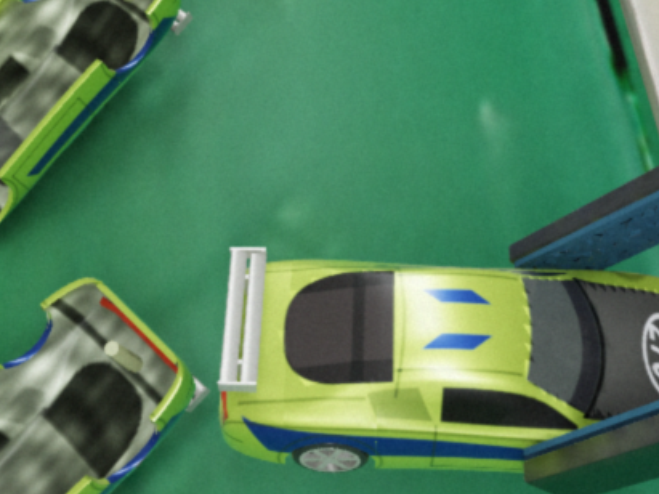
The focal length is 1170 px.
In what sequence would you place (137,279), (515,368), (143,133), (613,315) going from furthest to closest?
1. (143,133)
2. (137,279)
3. (613,315)
4. (515,368)

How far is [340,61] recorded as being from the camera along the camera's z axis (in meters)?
0.478

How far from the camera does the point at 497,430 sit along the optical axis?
298 mm

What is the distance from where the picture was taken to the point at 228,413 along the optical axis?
0.302m

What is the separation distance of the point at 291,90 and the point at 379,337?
194 millimetres

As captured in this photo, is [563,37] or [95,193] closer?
[95,193]

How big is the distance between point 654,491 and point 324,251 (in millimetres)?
142

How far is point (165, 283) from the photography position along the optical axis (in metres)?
0.421

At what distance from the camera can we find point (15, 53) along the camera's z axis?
0.457 metres

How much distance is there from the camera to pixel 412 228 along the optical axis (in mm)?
434

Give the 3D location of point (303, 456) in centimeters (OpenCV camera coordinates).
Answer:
(-0.7, 5.5, 30.8)

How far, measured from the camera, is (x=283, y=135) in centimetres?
45.8

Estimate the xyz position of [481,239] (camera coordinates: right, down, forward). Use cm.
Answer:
(5.6, -0.3, 43.1)

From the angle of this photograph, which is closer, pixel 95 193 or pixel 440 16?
pixel 95 193

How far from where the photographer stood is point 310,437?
0.983 feet

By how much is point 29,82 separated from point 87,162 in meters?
0.043

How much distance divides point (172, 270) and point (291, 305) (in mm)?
122

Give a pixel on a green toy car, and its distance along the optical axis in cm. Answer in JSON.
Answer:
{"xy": [579, 334], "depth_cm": 30.8}
